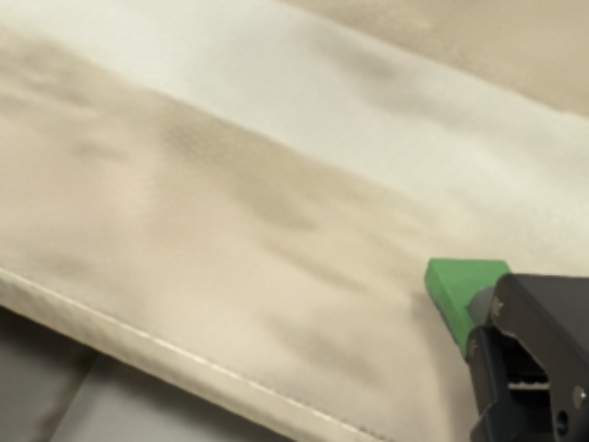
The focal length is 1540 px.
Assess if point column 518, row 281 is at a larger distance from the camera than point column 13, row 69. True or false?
false
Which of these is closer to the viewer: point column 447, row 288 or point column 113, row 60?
Going with point column 447, row 288.
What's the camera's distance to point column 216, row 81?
Looks like 0.523 metres.
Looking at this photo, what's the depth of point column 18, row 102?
The depth is 0.510 metres.
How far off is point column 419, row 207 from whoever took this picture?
Somewhere near 0.486 metres.
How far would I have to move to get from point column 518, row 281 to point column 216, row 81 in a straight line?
approx 0.187 metres
